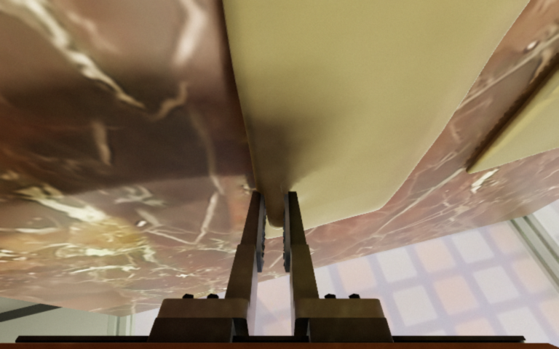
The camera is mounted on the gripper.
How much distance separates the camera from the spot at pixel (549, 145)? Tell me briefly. Estimated at 23.0 centimetres.
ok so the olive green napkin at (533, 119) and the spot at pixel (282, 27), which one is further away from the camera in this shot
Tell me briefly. That's the olive green napkin at (533, 119).
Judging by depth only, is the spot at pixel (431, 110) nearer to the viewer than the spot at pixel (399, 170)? Yep.
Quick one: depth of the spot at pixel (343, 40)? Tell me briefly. Approximately 9.8 centimetres.
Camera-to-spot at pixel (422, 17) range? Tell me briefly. It's roughly 10.1 centimetres from the lens.
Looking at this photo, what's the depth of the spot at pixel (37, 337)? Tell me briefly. 8.2 centimetres or so.
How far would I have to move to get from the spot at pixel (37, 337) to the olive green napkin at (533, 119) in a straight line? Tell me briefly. approx 27.3 centimetres
